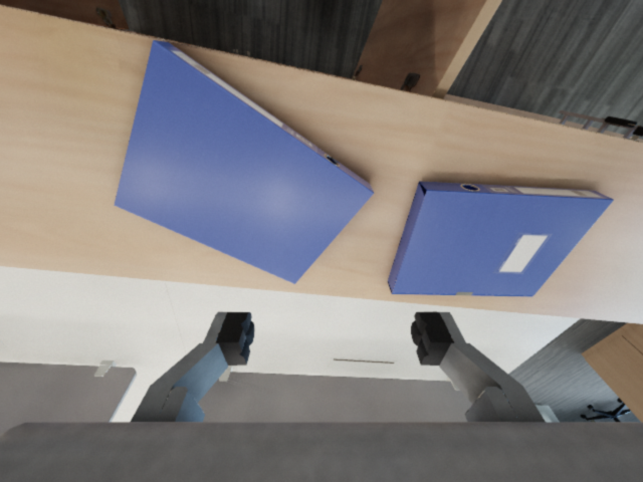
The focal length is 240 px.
What is the direct line distance between the point at [348, 204] and the blue folder at pixel [431, 261] in cm?
20.6
Is the blue folder at pixel [431, 261] in front of the point at [556, 25], as seen from the camera? Return a boolean.
True
Along the viewing direction, how far away is the point at [348, 204] in cm?
38.2
Hey, which is nearer the camera, the point at [45, 73] or the point at [602, 312]?
point at [45, 73]
Tell me which of the point at [135, 445] and the point at [45, 274] sits nearer to the lens.
point at [135, 445]
distance camera the point at [25, 326]
Use cm.
84.3
